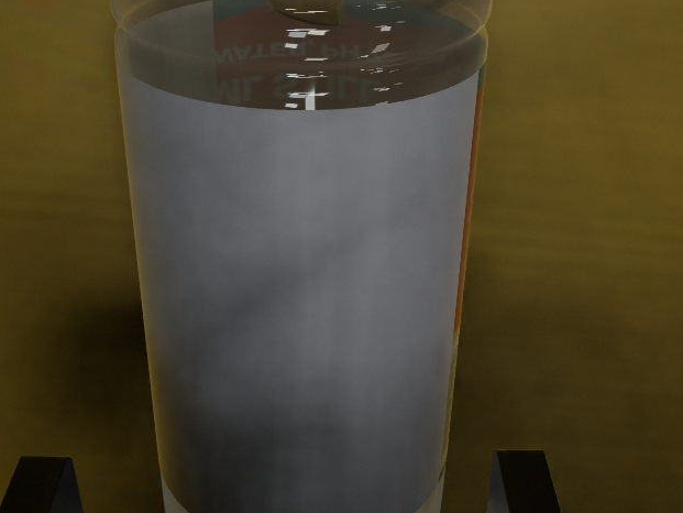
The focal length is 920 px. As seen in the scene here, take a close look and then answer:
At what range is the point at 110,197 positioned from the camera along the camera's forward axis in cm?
20.7

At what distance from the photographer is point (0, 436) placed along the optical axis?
238 mm

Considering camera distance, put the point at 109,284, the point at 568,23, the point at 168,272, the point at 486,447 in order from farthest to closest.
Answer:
the point at 486,447 > the point at 109,284 > the point at 568,23 > the point at 168,272

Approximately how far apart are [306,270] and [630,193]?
9.9cm

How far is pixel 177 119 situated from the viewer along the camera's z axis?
135 millimetres

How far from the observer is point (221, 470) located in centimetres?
16.8

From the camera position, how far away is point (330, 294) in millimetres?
145

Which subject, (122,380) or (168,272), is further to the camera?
(122,380)

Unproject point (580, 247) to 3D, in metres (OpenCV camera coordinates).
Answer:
(0.056, -0.002, 0.216)

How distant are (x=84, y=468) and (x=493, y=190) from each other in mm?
129

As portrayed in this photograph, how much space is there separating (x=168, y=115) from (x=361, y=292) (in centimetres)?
4.1

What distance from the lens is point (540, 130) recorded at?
0.20 meters

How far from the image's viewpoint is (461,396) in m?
0.23

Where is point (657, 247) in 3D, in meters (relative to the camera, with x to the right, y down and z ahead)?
(0.074, -0.002, 0.216)

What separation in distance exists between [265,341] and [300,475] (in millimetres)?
29

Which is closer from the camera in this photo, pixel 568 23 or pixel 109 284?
pixel 568 23

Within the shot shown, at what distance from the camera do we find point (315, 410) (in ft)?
0.51

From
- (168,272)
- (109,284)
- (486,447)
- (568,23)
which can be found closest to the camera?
(168,272)

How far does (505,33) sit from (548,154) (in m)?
0.03

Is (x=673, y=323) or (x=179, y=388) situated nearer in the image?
(x=179, y=388)

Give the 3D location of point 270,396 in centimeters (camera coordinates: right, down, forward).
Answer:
(-1.2, 2.4, 15.6)

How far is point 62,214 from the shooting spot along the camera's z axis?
20.9 cm
